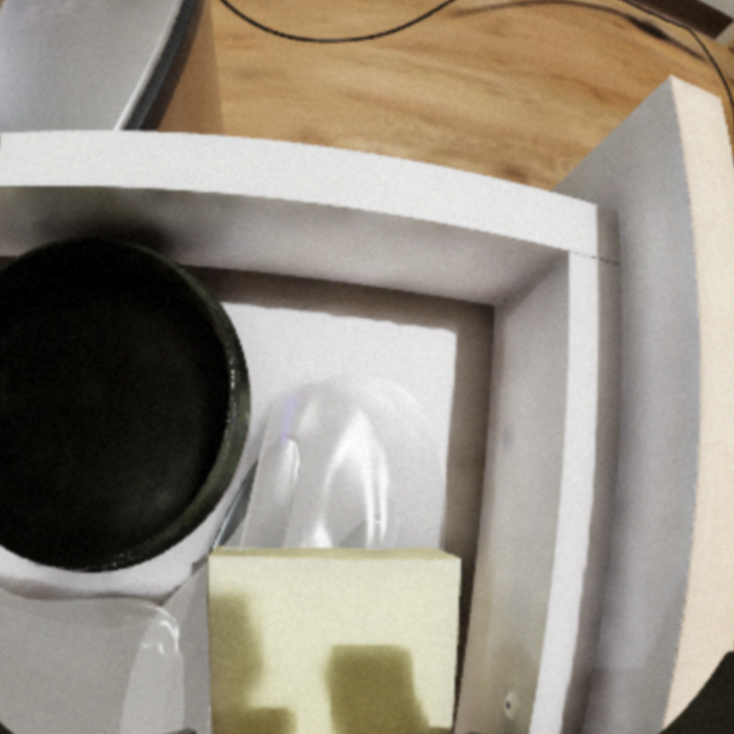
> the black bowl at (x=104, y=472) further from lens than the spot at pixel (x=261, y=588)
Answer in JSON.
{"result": true}
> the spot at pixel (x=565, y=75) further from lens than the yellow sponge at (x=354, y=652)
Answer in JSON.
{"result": true}
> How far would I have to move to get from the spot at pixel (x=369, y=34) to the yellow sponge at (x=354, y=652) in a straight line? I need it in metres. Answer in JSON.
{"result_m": 1.195}
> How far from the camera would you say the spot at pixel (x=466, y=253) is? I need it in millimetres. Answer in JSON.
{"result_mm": 151}
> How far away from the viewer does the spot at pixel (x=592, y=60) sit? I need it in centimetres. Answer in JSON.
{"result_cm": 114.2}
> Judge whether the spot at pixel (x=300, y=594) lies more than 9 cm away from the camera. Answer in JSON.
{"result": true}
